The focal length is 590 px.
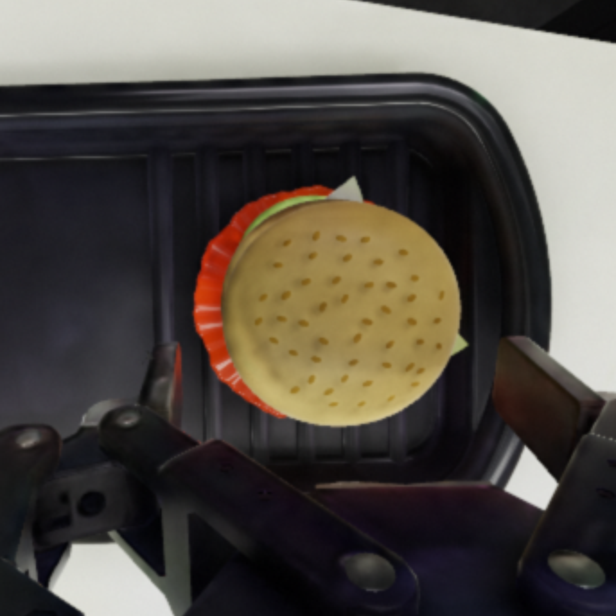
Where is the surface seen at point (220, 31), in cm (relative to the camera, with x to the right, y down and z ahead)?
(-3.2, -10.2, 20.8)

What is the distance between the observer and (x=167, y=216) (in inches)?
8.24

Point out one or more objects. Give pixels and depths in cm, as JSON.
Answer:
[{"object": "toy burger", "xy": [300, 270], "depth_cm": 15.6}]

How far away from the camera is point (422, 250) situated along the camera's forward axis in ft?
0.541

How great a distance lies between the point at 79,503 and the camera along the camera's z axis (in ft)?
0.356

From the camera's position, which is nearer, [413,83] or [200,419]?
[413,83]

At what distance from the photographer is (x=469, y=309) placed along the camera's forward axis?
0.211 metres

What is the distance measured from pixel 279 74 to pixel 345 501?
163mm

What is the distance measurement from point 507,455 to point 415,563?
0.428 feet

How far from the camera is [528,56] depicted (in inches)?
8.86

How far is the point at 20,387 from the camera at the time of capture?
0.210 m

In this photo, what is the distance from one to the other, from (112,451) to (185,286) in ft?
0.367

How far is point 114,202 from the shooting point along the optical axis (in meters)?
0.208

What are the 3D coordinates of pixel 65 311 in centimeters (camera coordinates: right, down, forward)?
(-9.1, 0.1, 20.9)

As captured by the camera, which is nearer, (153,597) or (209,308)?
(209,308)

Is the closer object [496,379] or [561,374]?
[561,374]

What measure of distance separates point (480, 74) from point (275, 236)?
11.6 cm

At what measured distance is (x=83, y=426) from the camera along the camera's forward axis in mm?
120
